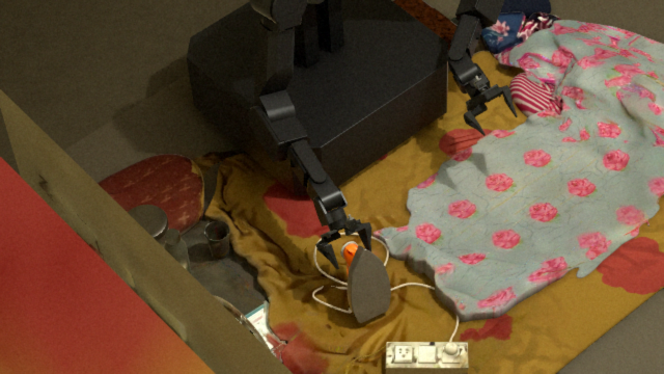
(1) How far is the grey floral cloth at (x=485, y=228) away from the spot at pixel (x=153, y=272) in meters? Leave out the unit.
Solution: 0.97
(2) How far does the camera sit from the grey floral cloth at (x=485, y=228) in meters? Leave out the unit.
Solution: 4.61
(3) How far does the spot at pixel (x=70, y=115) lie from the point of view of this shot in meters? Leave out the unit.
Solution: 4.99
